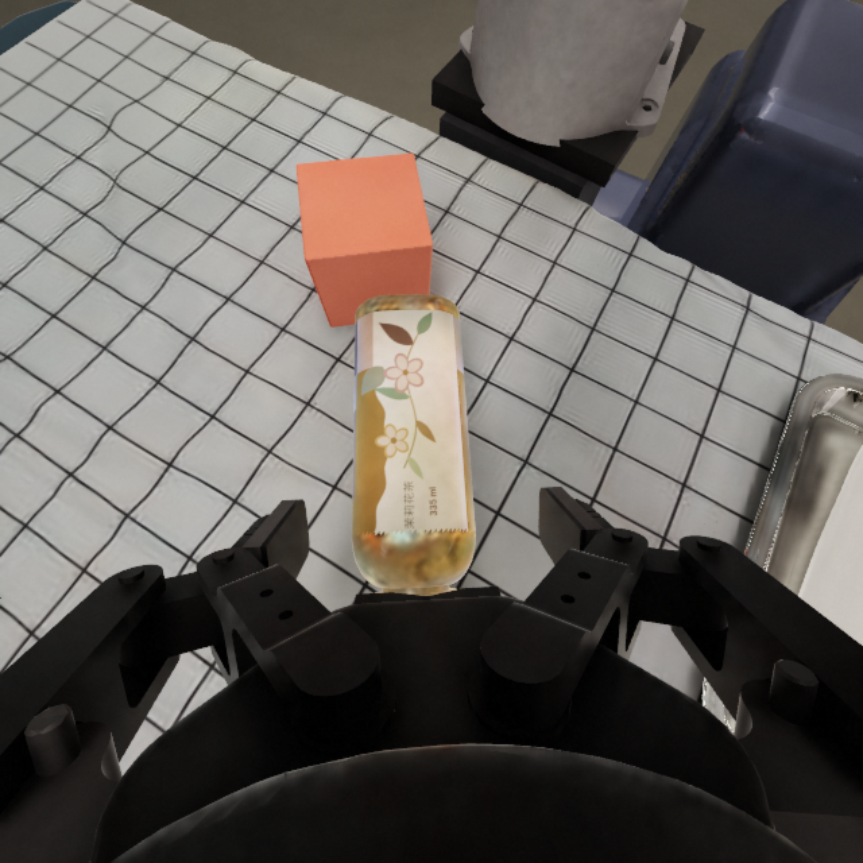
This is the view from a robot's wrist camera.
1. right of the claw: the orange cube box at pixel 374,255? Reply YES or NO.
NO
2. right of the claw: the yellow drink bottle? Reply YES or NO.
NO
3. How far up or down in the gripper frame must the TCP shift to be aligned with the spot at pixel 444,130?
up by 0.250 m
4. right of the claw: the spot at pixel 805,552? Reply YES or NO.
YES
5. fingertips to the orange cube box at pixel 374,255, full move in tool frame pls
left by 0.025 m, then up by 0.111 m, then forward by 0.096 m
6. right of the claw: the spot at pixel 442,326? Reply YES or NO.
YES
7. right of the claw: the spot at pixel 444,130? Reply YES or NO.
YES
